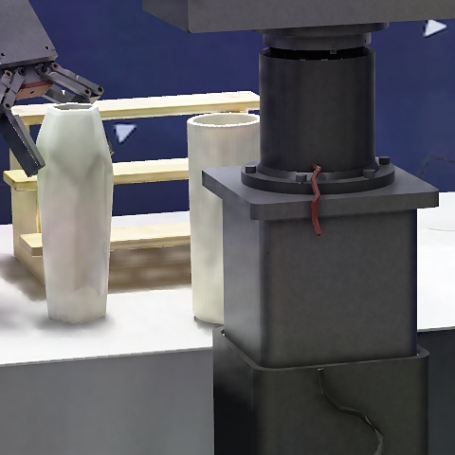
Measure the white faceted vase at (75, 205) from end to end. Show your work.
Actual size ~ 22.2 cm
Edges: (73, 103), (78, 323)
Size in the image = sqrt((78 - 73)**2 + (323 - 103)**2) = 220 px
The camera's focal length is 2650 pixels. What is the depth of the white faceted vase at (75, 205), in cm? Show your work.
Depth = focal length * actual size / size in the image = 2650 * 22.2 / 220 = 267.4 cm
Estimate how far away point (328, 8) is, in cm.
220.5
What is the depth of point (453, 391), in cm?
264.8
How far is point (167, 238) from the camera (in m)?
2.802
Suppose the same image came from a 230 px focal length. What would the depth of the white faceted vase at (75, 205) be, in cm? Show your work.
Depth = focal length * actual size / size in the image = 230 * 22.2 / 220 = 23.2 cm
